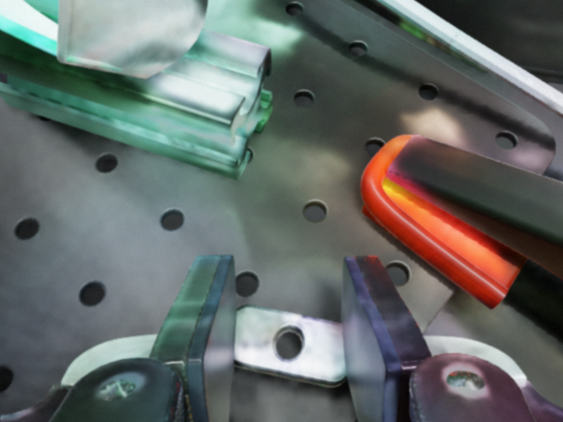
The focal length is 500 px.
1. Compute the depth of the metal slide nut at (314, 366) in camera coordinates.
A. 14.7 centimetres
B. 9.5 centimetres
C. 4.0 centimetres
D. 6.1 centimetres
B
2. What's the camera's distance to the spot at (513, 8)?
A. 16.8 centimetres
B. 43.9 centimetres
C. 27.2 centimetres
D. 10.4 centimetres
A
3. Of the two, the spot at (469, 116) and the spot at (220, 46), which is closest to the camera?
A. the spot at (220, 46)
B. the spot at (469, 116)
A
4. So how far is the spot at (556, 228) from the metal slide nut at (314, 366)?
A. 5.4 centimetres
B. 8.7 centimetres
A
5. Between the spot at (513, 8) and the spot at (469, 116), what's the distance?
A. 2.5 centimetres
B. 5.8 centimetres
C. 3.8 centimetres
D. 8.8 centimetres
B
